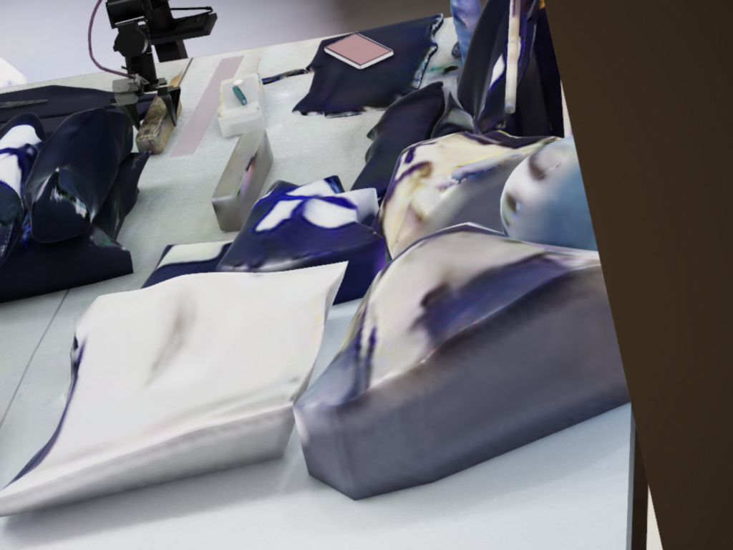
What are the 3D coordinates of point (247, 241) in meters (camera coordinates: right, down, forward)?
(-0.206, -0.057, 4.064)

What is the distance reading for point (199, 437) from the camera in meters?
3.54

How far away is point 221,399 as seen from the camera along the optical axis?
11.954 feet

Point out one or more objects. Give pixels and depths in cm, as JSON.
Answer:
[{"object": "grey bar", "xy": [228, 199], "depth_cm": 431.1}, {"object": "flat straight strip", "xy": [213, 87], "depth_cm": 496.3}, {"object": "folded white cloth", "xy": [187, 364], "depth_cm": 379.6}]

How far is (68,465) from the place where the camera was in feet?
11.75

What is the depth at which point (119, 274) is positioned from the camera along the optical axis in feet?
14.07

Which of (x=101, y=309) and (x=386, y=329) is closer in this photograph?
(x=386, y=329)

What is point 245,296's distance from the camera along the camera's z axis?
3.90 meters

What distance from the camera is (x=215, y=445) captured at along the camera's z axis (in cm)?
356.0

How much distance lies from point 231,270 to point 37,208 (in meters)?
0.42

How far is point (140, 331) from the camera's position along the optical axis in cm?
391.9

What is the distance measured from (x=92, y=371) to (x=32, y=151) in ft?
2.19

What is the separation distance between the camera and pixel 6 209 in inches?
166.15

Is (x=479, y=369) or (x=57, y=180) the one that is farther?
(x=57, y=180)

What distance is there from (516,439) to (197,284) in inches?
28.51

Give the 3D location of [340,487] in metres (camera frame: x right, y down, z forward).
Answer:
(-0.039, 0.314, 3.481)

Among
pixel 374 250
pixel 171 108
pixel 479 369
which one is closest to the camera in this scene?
pixel 479 369

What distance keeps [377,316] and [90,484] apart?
0.51m
